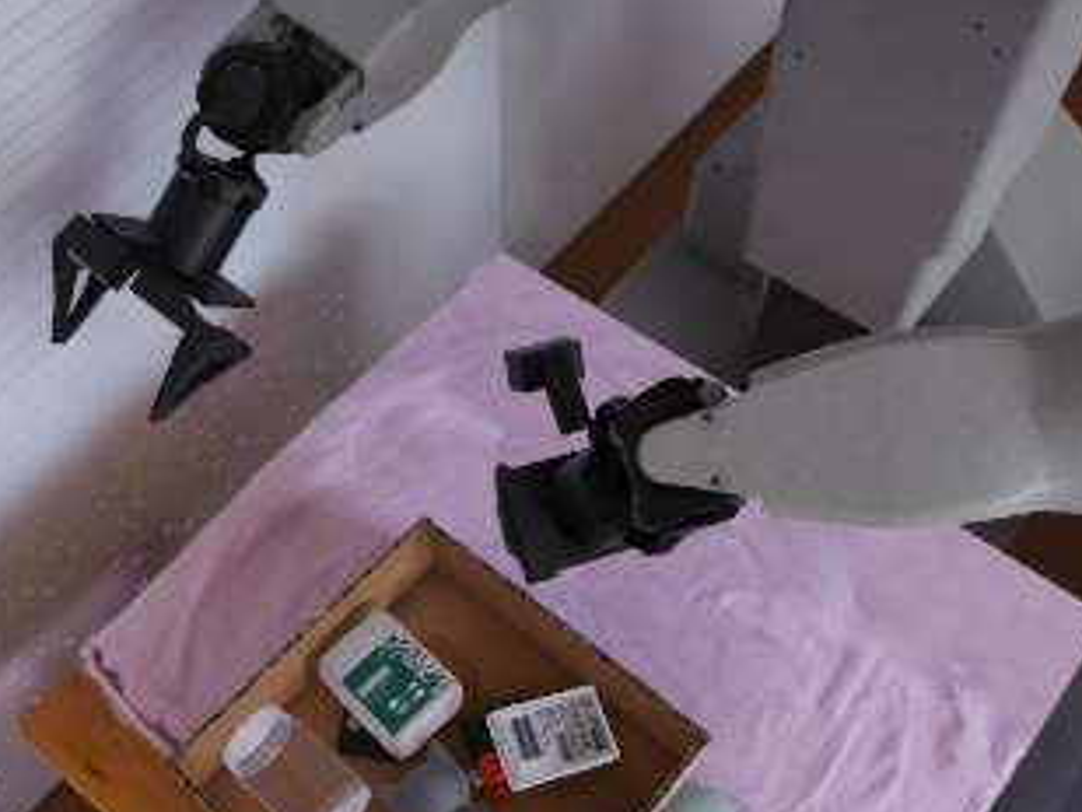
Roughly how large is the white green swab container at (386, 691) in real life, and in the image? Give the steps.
Real size ≈ 7.0 cm
Edge pixels: (364, 656), (437, 729)
Size in the image = √((437 − 364)² + (729 − 656)²) = 103 px
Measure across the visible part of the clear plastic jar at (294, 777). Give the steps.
Real size ≈ 5.4 cm
Edge pixels: (267, 808), (324, 745)
Size in the image = √((324 − 267)² + (808 − 745)²) = 85 px
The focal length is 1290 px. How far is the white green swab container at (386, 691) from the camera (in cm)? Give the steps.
Depth = focal length × real size / size in the image = 1290 × 7.0 / 103 = 87.7 cm
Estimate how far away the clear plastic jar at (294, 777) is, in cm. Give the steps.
Depth = focal length × real size / size in the image = 1290 × 5.4 / 85 = 82.0 cm
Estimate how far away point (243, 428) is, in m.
1.34
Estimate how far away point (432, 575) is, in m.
0.96
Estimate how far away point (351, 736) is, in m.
0.89
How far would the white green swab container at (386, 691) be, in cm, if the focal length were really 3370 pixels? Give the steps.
Depth = focal length × real size / size in the image = 3370 × 7.0 / 103 = 229.0 cm
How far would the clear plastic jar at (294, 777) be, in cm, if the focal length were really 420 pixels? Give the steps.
Depth = focal length × real size / size in the image = 420 × 5.4 / 85 = 26.7 cm
